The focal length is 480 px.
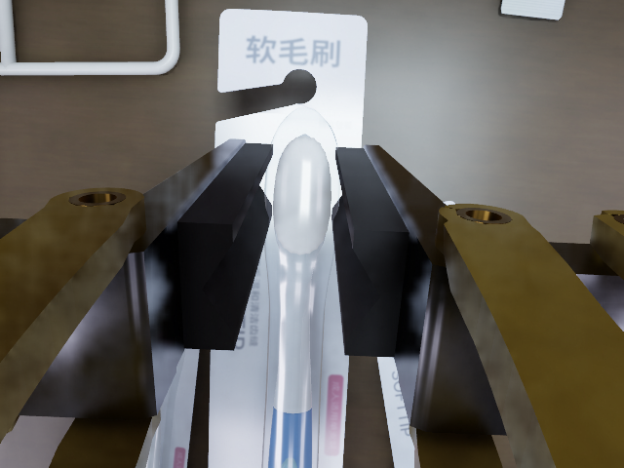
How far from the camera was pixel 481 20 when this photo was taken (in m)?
0.187

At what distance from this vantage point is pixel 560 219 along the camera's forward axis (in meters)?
0.197

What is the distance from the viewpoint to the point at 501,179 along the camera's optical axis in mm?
195

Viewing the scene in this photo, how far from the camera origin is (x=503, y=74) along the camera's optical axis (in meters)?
0.190

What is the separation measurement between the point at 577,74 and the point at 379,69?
7.8 centimetres

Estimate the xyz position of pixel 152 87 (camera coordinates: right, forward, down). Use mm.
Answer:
(-63, 190, -58)

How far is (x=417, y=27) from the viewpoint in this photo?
0.615 feet

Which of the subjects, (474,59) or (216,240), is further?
(474,59)

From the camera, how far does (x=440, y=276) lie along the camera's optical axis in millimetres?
52

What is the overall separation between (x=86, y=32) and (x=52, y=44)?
0.047ft

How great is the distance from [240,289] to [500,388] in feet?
0.189

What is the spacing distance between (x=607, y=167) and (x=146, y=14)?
7.61 inches

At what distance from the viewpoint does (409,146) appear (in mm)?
193

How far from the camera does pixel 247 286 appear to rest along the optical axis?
0.281 ft

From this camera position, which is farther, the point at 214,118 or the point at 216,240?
the point at 214,118

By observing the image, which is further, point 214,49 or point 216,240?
point 214,49

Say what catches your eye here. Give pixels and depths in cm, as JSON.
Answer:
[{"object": "white wire rack", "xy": [172, 50], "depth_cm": 18.3}]

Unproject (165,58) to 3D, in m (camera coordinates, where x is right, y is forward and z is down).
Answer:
(-0.056, 0.183, -0.067)
